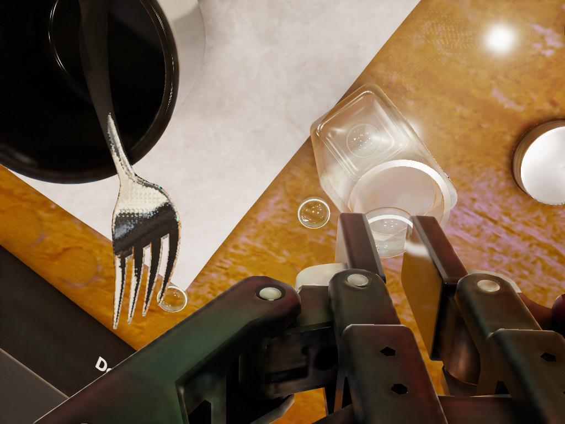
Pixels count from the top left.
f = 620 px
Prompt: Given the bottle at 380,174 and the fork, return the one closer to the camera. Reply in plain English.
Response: Should be the fork.

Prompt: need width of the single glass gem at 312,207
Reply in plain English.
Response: Best guess: 17 mm.

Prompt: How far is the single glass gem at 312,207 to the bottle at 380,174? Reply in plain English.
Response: That's roughly 40 mm.

